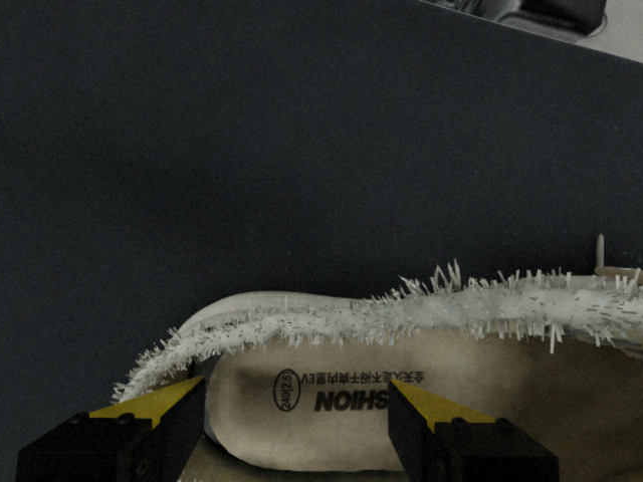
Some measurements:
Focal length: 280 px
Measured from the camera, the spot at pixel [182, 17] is 15.0 cm away.
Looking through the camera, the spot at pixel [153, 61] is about 14.6 cm away.
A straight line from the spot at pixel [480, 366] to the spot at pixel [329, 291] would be 7.8 cm long.
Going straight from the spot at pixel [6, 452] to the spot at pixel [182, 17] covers 23.4 cm.
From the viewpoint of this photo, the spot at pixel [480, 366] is 13.4 cm away.
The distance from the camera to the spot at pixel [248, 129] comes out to 14.8 cm.
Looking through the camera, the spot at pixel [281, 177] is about 14.7 cm away.
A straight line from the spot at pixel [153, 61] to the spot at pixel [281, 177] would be 9.4 cm long.
